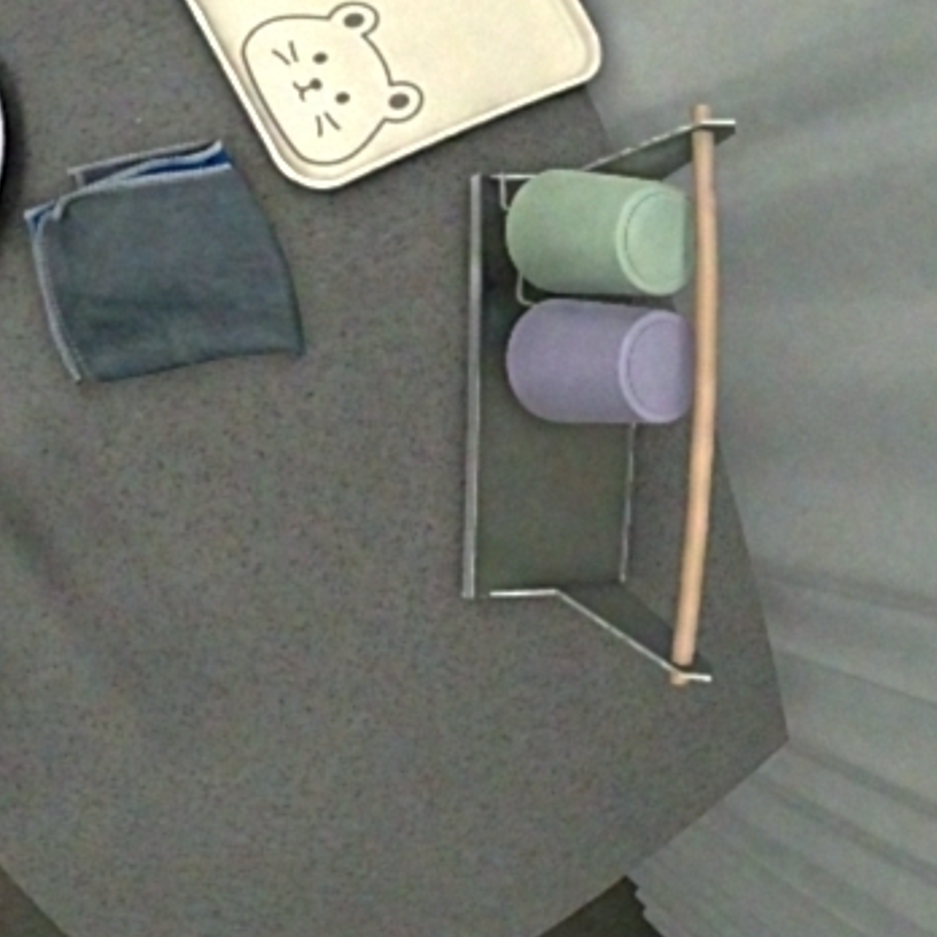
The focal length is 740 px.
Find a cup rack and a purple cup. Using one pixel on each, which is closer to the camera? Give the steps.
Cup rack: pixel (521, 469), depth ≈ 51.0 cm
Purple cup: pixel (620, 386), depth ≈ 38.8 cm
Comparison: 38.8 < 51.0
Closer: purple cup
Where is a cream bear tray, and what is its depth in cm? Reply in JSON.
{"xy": [378, 55], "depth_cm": 44.4}
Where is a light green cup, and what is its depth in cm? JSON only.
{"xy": [620, 254], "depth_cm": 37.1}
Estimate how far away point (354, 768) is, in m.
0.515
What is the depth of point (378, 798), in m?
0.525
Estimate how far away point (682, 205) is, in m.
0.375
